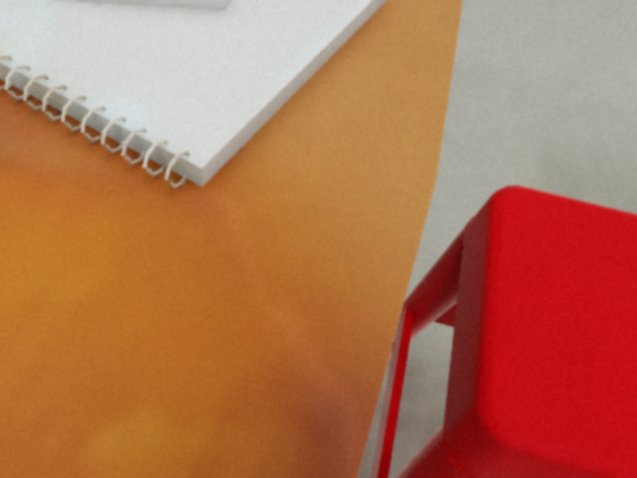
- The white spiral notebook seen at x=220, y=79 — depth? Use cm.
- The white spiral notebook seen at x=220, y=79 sits about 25 centimetres away.
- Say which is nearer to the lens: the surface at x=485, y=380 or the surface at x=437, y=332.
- Going with the surface at x=485, y=380.
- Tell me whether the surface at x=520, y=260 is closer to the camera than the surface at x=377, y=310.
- No.
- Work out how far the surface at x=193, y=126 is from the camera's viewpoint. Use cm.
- It's 23 centimetres away.
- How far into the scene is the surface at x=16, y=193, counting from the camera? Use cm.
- The depth is 21 centimetres.
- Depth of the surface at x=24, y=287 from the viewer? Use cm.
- Estimated at 19 centimetres.
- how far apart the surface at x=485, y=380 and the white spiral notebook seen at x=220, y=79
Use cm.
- Around 30 centimetres, point to point.
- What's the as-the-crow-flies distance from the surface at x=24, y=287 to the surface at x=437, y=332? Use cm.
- 85 centimetres
